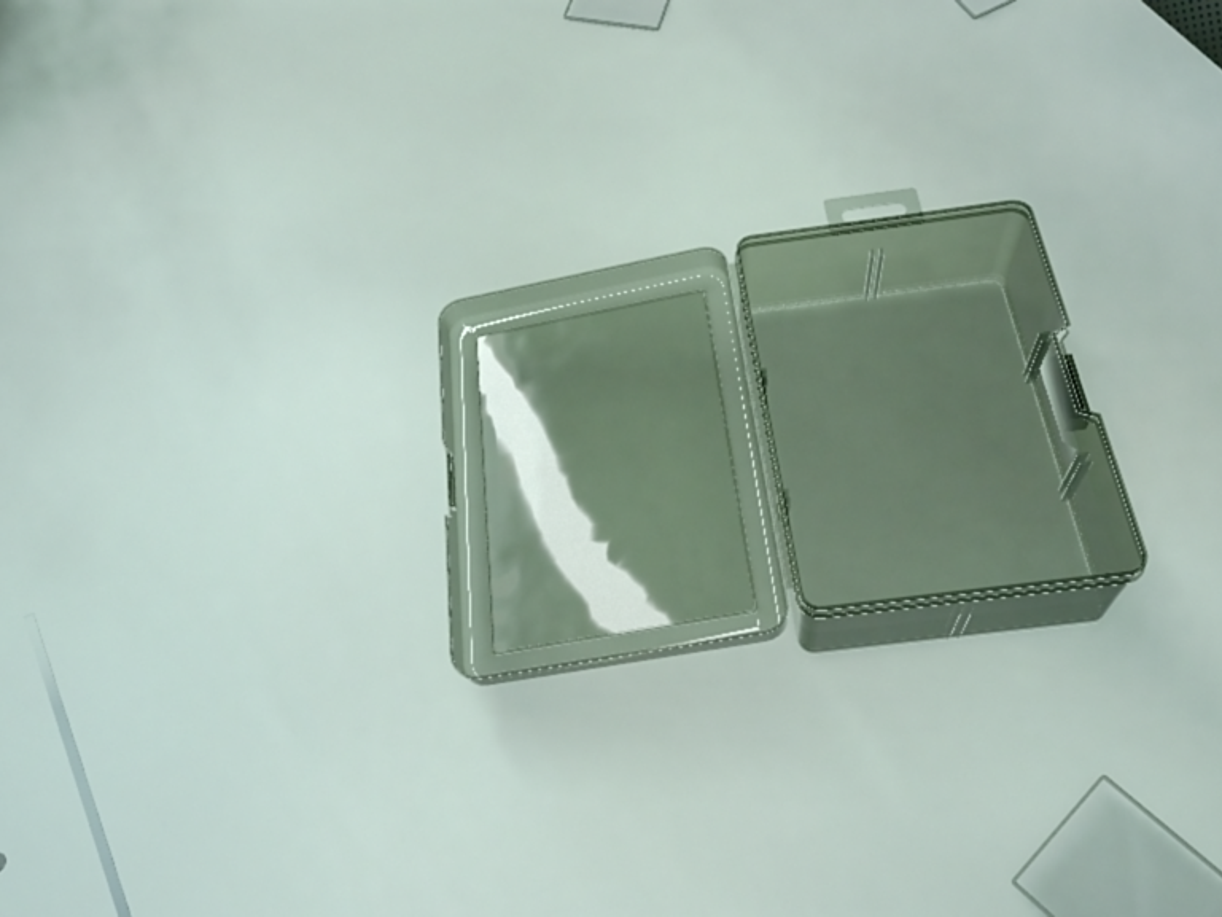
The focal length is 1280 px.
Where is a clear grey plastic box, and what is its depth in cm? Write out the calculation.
Location: (627, 433)
Edge pixels: (447, 467), (1084, 396)
Apparent size = sqrt((1084 - 447)^2 + (467 - 396)^2) = 641 px
Physical size ≈ 23.5 cm
Depth = focal length * physical size / apparent size = 1280 * 23.5 / 641 = 46.9 cm
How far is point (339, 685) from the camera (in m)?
0.475
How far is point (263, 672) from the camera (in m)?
0.481
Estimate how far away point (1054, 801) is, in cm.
42.5
